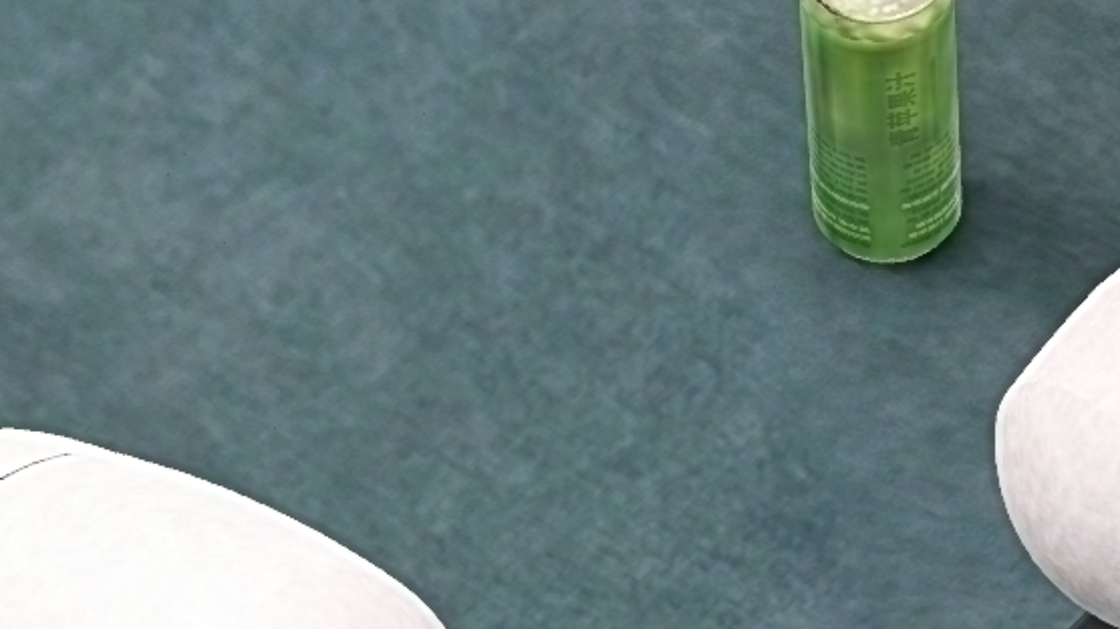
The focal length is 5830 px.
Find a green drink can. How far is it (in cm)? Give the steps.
Pixel: (873, 121)
Opposite edges: (805, 92), (956, 86)
Apparent size = sqrt((956 - 805)^2 + (92 - 86)^2) = 151 px
Real size: about 5.7 cm
Depth = focal length * real size / apparent size = 5830 * 5.7 / 151 = 220.1 cm
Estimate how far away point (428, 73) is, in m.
2.34
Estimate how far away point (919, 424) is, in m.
2.21
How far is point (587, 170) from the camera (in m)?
2.30
